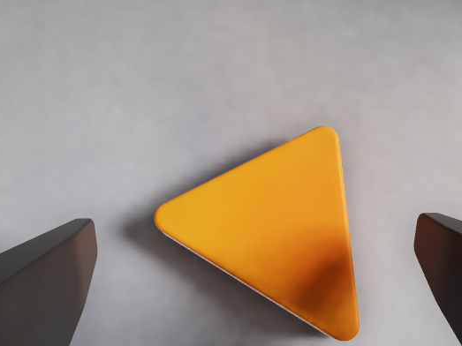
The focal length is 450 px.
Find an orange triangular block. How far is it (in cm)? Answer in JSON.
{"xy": [244, 211], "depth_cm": 12.6}
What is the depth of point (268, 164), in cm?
13.0
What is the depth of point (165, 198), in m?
0.14
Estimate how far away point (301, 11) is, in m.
0.16
